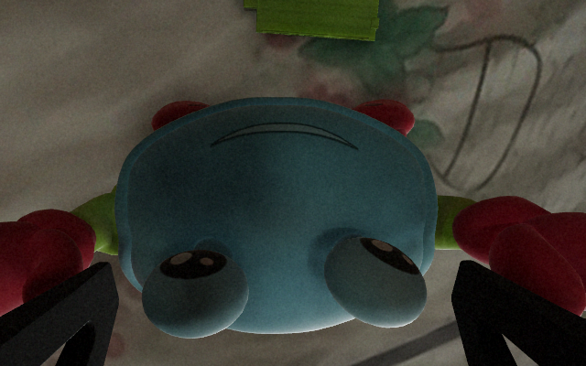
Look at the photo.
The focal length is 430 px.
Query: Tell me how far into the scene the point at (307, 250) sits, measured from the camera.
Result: It's roughly 12.6 cm from the lens.
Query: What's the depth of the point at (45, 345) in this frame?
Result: Around 8.0 cm.
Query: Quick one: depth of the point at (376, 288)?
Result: Depth: 9.8 cm.
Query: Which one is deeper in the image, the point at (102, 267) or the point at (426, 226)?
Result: The point at (426, 226), I'd say.
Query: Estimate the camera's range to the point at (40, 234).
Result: It's about 11.7 cm away.
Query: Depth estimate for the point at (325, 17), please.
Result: Looks like 20.7 cm.
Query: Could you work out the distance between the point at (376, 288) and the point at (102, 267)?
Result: Around 6.5 cm, point to point.
